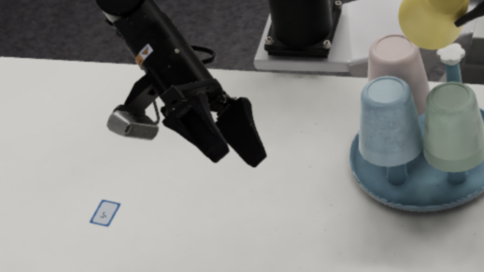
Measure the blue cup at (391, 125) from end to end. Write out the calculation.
Actual size ~ 10.1 cm
Endpoints: (391, 76), (391, 166)
Size in pixels = 166 - 76 = 90 px
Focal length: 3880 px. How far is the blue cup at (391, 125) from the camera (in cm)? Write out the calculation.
Distance from the camera = focal length * actual size / size in pixels = 3880 * 10.1 / 90 = 435.4 cm
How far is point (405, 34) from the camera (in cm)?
435.3
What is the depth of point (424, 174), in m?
4.45
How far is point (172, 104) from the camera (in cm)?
414.5
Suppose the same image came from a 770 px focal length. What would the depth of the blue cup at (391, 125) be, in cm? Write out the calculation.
Distance from the camera = focal length * actual size / size in pixels = 770 * 10.1 / 90 = 86.4 cm
